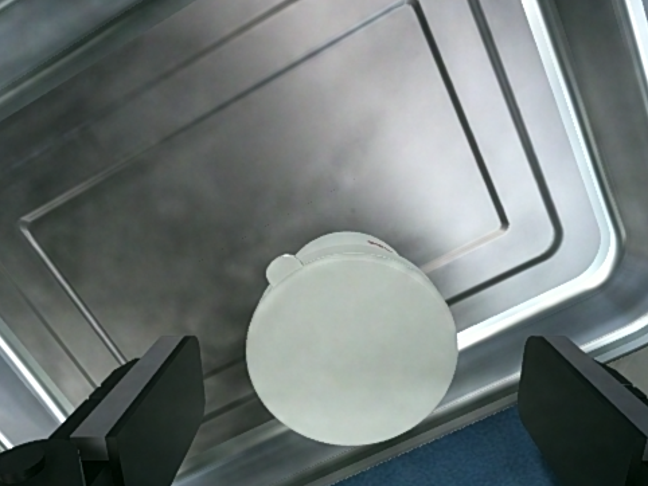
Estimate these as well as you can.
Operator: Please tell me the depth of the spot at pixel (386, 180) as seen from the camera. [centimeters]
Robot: 14.7 centimeters.
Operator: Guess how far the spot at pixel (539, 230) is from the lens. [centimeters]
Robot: 14.9 centimeters.
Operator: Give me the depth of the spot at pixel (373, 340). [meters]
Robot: 0.105 meters.
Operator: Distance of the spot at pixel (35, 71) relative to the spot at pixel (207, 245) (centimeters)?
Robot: 7.2 centimeters.
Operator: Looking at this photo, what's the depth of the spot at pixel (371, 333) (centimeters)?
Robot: 10.5 centimeters.
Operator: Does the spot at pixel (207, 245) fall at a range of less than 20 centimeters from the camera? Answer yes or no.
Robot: Yes.
